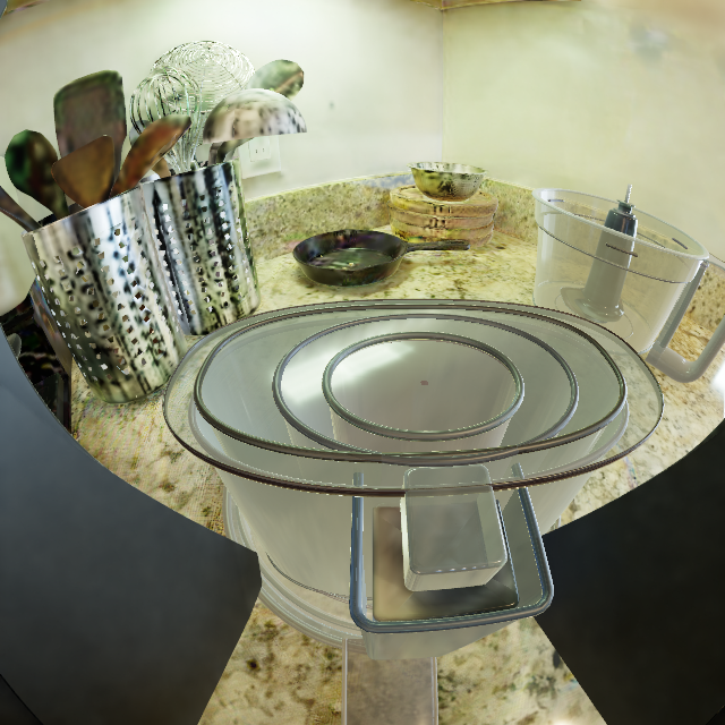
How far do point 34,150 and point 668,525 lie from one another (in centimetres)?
40.5

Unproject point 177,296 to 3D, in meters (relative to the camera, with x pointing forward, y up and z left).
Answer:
(0.335, 0.070, 0.195)

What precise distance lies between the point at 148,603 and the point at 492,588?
6.3cm

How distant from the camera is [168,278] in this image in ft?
1.059

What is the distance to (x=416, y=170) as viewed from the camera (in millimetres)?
499

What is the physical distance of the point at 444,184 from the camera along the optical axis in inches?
19.15

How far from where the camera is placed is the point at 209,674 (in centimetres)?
4.4

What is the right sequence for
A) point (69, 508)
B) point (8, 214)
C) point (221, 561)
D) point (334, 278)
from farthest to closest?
1. point (334, 278)
2. point (8, 214)
3. point (221, 561)
4. point (69, 508)

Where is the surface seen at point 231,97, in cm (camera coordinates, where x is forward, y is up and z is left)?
(20.2, 19.8, 9.8)

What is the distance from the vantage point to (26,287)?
246 mm

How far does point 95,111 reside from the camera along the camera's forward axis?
0.671 feet

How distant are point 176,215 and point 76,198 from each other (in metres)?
0.100

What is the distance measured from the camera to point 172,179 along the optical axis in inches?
10.20

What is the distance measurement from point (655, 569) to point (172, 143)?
0.341 m

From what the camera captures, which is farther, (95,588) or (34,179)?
(34,179)

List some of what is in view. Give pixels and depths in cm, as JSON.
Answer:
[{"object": "small black skillet", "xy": [348, 254], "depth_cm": 52.7}, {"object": "clear food processor lid", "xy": [386, 561], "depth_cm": 6.7}, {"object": "wooden spatula", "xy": [86, 187], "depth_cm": 21.3}, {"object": "steel ladle", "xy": [227, 118], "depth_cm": 20.1}, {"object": "steel utensil holder", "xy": [137, 374], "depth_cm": 27.5}, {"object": "wooden spoon", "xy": [162, 141], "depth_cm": 21.9}]

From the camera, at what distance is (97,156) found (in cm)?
20.5

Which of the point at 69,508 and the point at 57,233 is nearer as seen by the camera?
the point at 69,508
